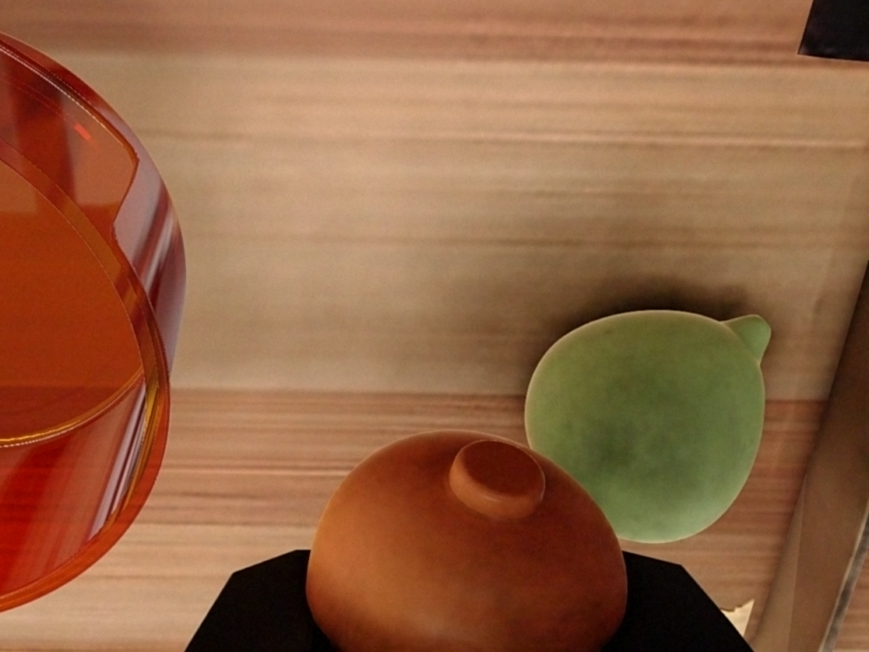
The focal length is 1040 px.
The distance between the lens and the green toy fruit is 147 mm.
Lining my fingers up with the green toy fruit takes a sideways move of 34 mm right.
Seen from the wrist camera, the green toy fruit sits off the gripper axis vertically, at 11 mm up.
